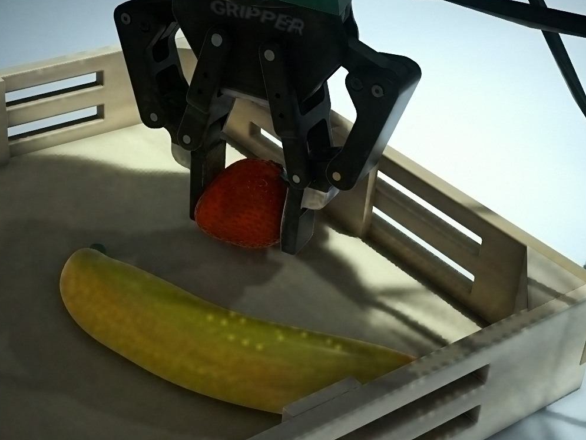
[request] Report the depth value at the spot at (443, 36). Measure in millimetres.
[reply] 804 mm
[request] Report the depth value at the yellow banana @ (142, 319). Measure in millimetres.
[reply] 438 mm
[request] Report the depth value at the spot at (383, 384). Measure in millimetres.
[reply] 390 mm
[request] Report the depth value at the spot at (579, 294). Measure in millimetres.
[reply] 446 mm
